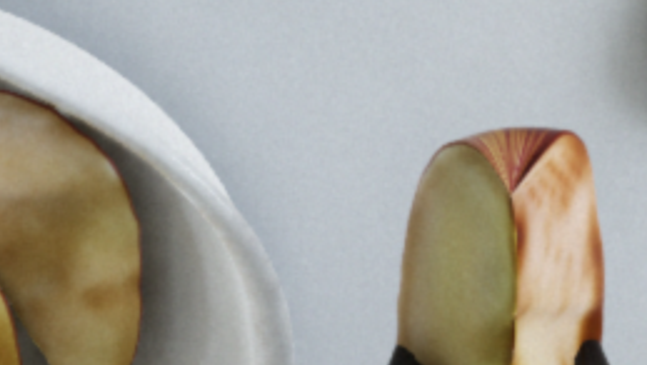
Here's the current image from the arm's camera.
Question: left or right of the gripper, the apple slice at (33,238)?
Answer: Hmm, left.

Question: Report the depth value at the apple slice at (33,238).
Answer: 22.6 cm.

